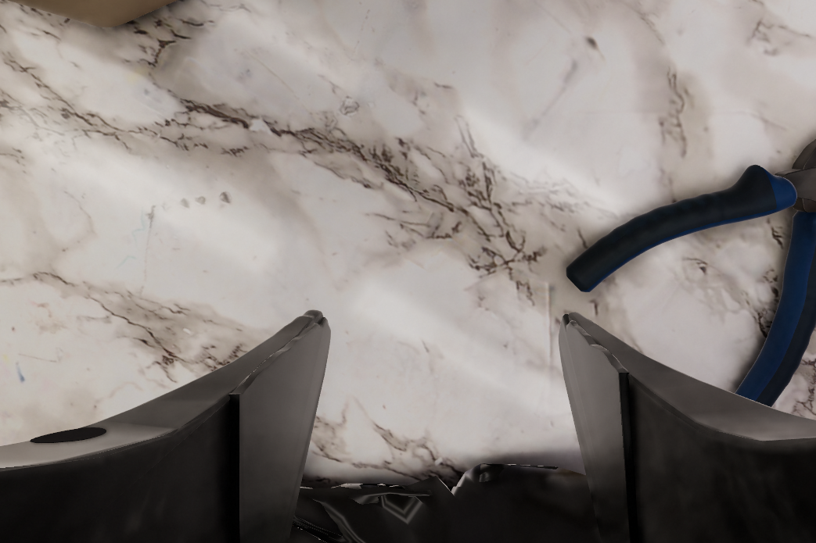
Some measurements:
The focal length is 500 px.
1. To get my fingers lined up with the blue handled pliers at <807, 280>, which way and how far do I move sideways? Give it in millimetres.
169 millimetres to the right
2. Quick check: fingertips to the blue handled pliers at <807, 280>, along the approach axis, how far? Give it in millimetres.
About 67 millimetres
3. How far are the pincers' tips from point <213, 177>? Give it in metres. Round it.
About 0.16 metres
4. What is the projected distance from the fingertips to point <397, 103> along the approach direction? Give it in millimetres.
About 129 millimetres
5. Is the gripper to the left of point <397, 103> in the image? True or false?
False
